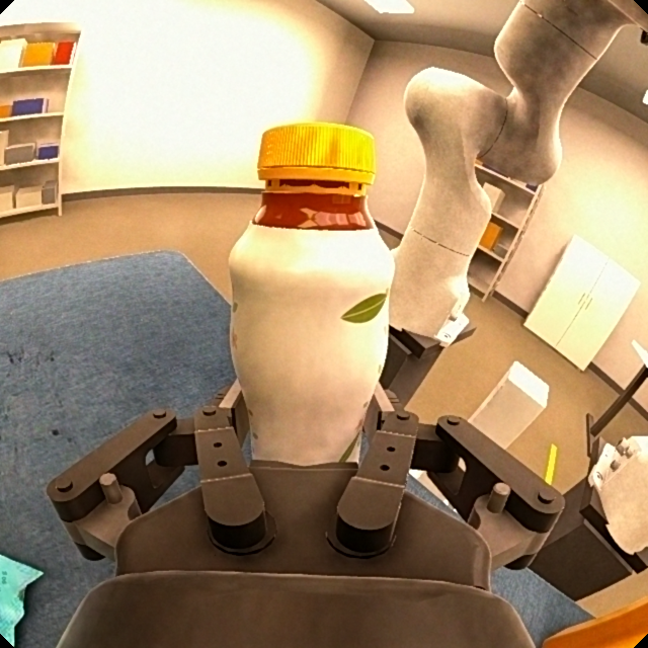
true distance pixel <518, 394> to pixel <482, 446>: 40.9 cm
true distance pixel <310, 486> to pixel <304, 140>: 9.3 cm
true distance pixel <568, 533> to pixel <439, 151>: 54.1 cm
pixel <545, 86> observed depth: 20.6 cm
